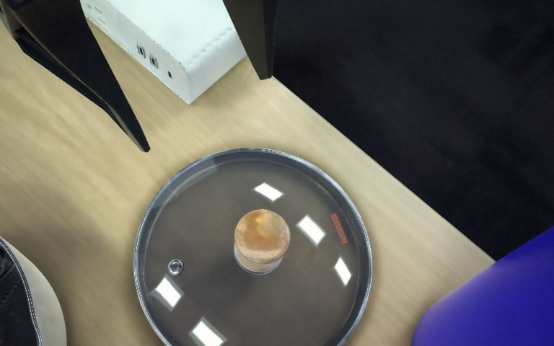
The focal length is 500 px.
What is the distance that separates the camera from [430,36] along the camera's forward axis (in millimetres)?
1454

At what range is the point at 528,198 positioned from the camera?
128.2cm

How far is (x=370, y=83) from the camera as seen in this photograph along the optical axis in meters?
1.360

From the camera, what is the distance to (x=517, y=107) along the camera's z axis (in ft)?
4.569

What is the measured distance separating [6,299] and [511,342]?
0.303m

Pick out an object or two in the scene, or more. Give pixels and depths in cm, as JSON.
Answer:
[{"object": "clear glass pot lid", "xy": [298, 274], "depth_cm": 34.2}]

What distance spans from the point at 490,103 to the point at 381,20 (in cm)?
38.7

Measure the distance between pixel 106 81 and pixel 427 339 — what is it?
0.247 metres

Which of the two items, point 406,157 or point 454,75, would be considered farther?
point 454,75

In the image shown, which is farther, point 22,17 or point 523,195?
point 523,195

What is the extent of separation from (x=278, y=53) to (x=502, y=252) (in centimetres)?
76.1

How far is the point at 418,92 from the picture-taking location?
53.88 inches

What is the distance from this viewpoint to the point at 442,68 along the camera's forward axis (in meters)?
1.412

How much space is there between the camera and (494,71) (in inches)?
56.45

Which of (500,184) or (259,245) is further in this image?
(500,184)

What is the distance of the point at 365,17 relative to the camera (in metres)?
1.450

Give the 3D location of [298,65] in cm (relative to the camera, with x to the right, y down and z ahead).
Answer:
(5.7, -28.8, 135.2)

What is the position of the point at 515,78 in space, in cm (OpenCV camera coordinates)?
(68.0, -26.8, 143.2)
